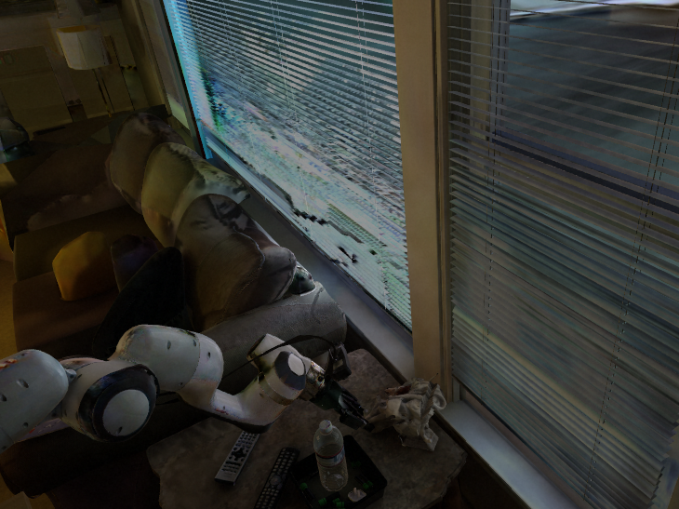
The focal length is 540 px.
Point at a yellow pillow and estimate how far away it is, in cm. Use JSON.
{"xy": [73, 274], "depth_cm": 205.2}
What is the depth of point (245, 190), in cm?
212.1
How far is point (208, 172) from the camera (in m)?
2.121
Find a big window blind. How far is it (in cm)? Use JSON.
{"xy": [353, 224], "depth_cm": 168.5}
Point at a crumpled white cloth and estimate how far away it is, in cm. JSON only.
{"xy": [405, 410], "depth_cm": 127.3}
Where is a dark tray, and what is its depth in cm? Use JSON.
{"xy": [303, 471], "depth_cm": 125.0}
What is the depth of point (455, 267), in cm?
122.6
